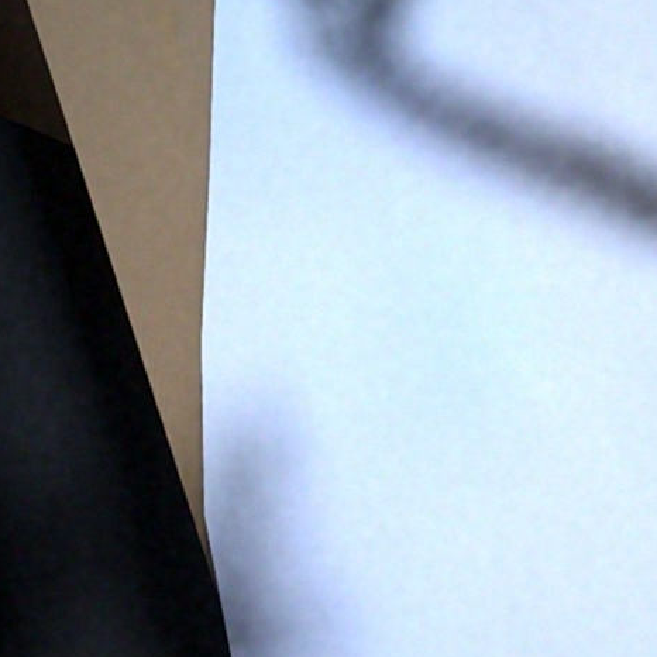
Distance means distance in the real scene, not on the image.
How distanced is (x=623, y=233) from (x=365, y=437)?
97 millimetres

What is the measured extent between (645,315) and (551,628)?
0.308 ft

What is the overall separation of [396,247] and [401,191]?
17 millimetres

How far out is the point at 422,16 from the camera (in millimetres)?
316

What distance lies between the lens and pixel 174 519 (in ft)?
2.207

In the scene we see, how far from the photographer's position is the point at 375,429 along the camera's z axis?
30.9cm

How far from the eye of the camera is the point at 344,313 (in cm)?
31.1

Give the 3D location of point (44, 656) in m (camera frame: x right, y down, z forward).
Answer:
(-0.177, 0.204, 0.671)

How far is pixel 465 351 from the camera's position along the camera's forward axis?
12.14 inches

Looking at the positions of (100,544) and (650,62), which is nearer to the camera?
(650,62)

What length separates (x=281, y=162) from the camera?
31.5 centimetres

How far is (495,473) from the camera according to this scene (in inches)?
12.04

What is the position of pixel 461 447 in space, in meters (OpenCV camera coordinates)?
(0.039, 0.035, 0.307)

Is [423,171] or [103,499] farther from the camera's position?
[103,499]

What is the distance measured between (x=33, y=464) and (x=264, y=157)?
424 mm

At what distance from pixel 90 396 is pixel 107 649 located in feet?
0.515

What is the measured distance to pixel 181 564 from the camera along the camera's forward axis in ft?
2.200

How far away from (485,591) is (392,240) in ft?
0.344

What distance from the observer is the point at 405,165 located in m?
0.313

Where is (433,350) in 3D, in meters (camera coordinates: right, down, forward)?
(0.031, 0.006, 0.309)

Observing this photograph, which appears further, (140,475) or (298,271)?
(140,475)
